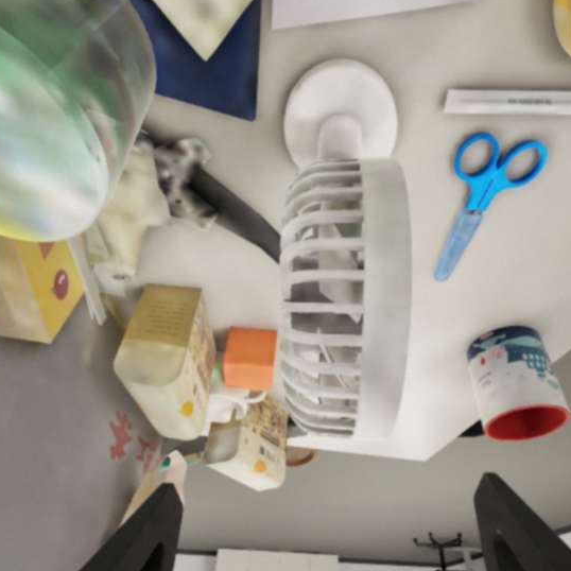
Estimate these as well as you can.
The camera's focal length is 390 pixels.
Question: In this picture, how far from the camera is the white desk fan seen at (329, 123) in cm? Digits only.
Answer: 25.2

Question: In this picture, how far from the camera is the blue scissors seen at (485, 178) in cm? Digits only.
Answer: 28.1

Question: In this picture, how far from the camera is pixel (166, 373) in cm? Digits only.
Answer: 31.0

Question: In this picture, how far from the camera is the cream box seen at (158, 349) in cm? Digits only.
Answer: 32.8

